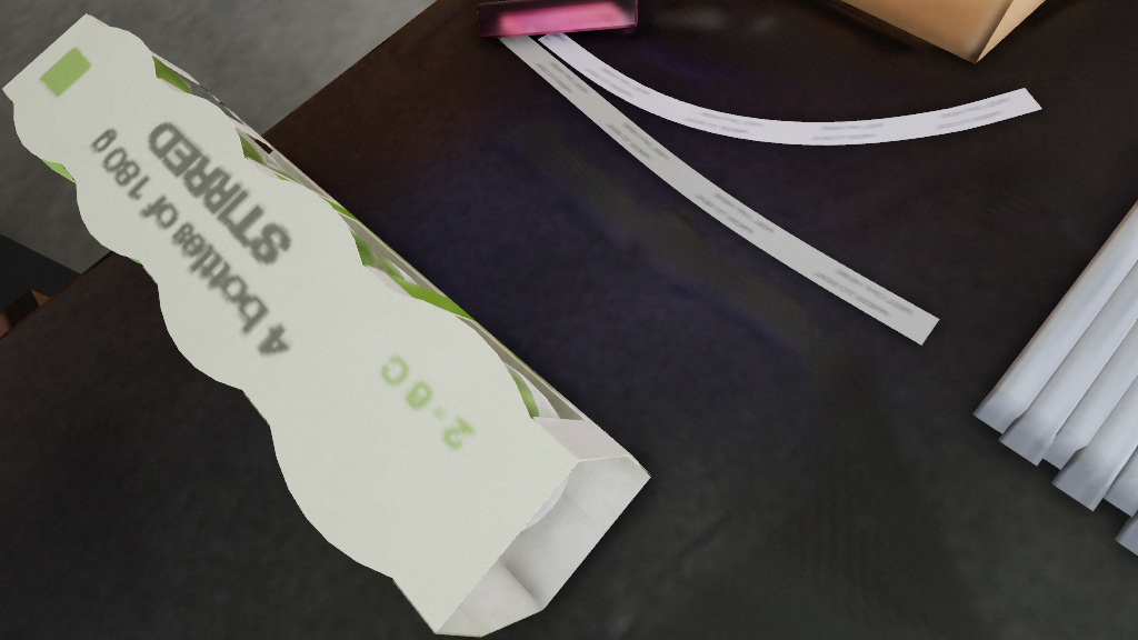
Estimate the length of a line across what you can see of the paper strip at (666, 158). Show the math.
Physical size ≈ 24.6 cm
Opposite edges: (515, 54), (926, 337)
Apparent size = √((926 − 515)² + (337 − 54)²) = 499 px
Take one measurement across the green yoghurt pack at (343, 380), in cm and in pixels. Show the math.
Physical size ≈ 27.9 cm
Opposite edges: (3, 87), (570, 575)
Apparent size = √((570 − 3)² + (575 − 87)²) = 748 px
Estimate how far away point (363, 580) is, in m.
0.216
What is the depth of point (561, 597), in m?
0.201
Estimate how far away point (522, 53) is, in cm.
31.6
